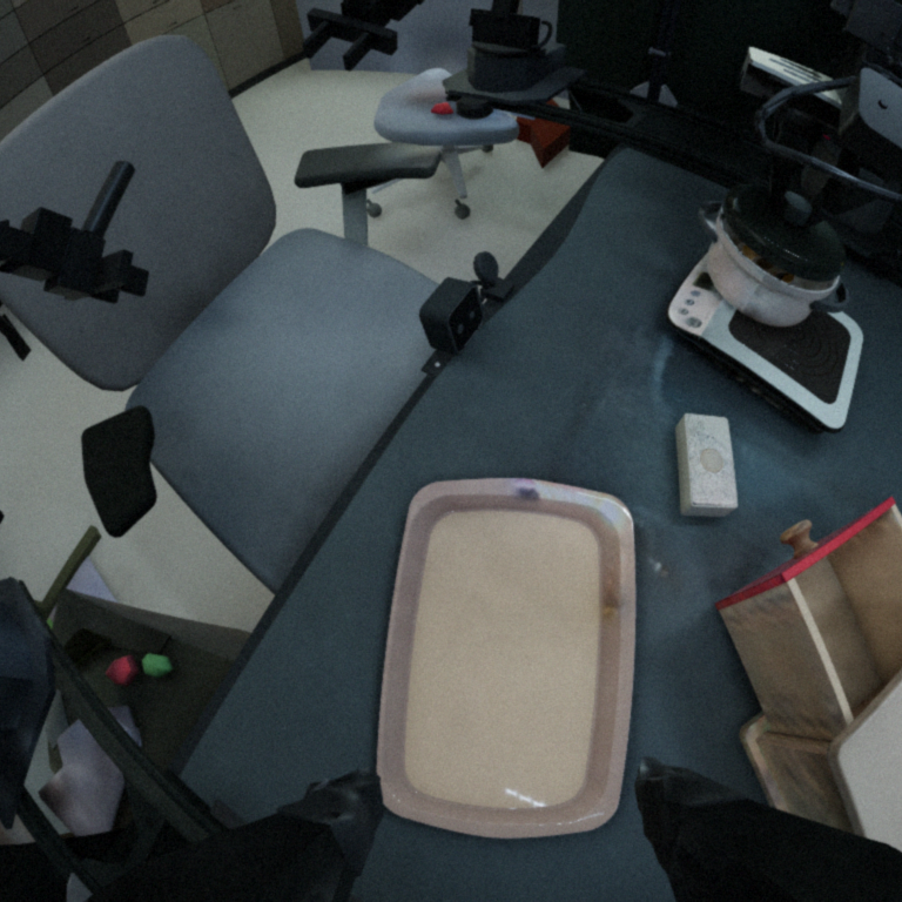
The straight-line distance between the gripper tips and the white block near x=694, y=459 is 0.26 meters.
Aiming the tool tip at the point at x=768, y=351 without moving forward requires 0.22 meters to the right and 0.14 meters up.
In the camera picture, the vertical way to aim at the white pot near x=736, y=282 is up.
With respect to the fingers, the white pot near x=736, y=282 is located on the right.
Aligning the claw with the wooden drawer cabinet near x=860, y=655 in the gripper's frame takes 0.26 meters to the right and 0.08 meters down.
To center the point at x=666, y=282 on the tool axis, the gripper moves 0.16 meters to the right and 0.21 meters up.
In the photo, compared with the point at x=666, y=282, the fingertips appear lower.
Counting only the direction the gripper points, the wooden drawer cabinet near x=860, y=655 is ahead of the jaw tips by 0.14 meters.
